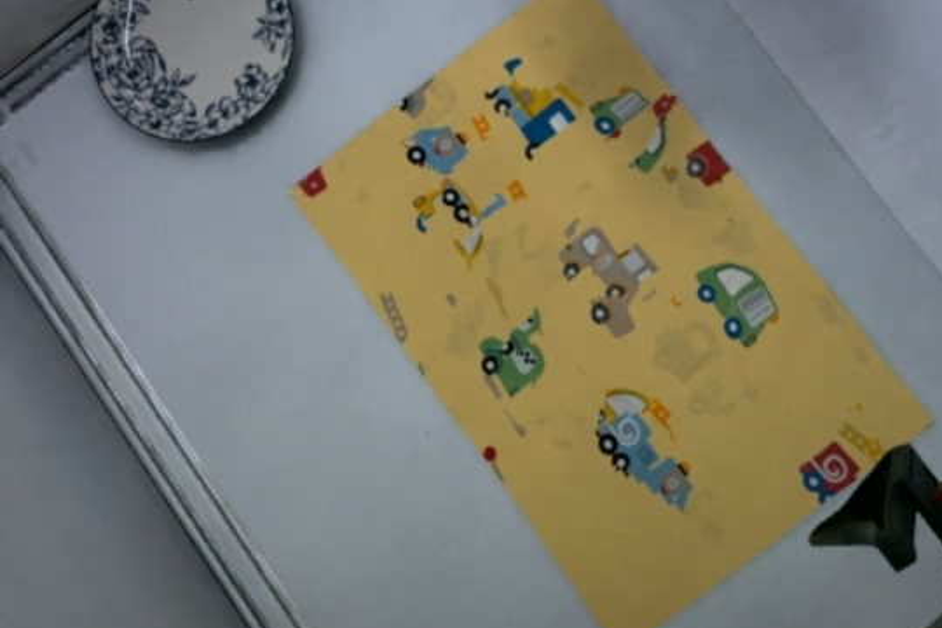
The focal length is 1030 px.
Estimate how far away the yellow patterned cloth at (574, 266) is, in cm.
100.9
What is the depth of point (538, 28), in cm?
103.2
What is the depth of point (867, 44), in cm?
99.4
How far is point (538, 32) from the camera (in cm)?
103.2
